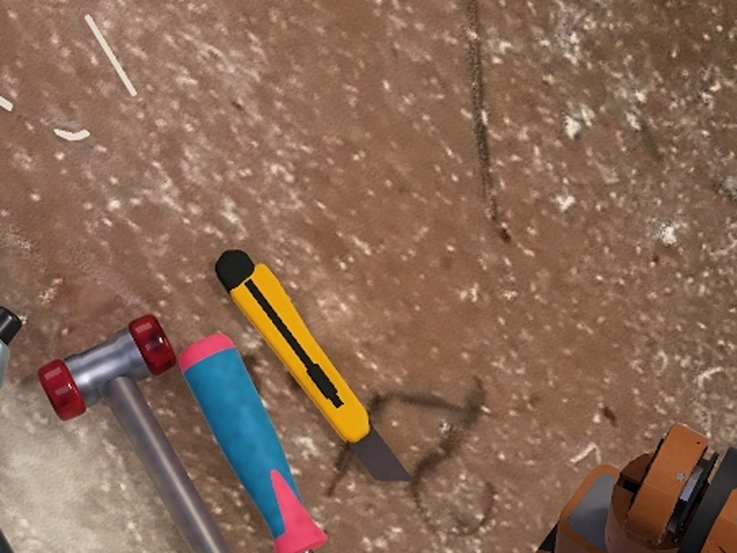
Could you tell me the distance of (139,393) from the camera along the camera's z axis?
1.800m

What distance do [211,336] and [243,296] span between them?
39mm

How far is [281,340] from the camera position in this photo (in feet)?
5.948

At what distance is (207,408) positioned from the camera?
1.787 m

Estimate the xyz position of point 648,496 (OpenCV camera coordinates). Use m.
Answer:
(0.116, 0.092, 1.413)

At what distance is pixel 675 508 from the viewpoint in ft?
4.661

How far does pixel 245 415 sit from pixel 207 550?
0.242 ft

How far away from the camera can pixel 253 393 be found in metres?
1.789

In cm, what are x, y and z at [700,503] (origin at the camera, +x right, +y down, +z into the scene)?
(13.7, 9.4, 140.7)

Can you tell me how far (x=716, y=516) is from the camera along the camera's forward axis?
140.6 cm

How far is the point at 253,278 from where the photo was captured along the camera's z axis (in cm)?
182.3

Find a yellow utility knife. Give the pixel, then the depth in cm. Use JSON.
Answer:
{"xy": [312, 366], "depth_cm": 180.6}

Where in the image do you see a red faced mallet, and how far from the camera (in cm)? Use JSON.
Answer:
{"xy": [66, 387], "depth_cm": 179.0}

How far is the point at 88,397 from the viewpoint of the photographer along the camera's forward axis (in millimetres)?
1796
